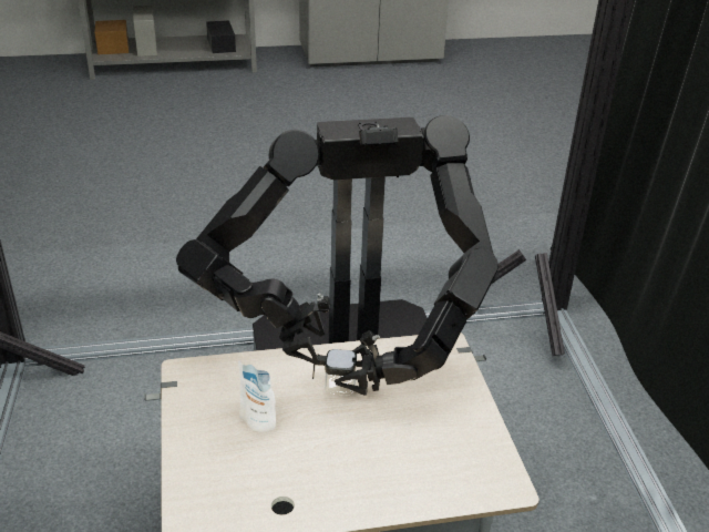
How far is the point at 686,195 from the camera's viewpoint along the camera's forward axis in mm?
2872

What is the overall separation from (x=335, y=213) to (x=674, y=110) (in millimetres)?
1367

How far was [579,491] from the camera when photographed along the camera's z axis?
266.2cm

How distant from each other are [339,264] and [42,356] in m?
1.188

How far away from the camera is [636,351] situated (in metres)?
3.146

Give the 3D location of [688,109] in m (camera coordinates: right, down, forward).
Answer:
(1.136, -0.533, 2.885)

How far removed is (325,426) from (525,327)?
5.041 ft

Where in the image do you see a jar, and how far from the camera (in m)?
(340, 367), 2.009 m

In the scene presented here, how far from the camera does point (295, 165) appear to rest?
83.91 inches

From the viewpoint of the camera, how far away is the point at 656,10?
120.55 inches

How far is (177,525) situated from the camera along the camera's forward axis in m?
1.753

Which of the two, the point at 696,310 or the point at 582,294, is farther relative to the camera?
the point at 582,294

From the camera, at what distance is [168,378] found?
2.120 m

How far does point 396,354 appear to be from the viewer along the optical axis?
2.026m

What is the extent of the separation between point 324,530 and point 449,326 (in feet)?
1.827

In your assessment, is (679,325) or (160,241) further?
(160,241)

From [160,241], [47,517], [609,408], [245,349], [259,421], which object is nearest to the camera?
[259,421]

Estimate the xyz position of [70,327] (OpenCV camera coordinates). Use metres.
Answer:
(-1.092, 0.236, 3.259)
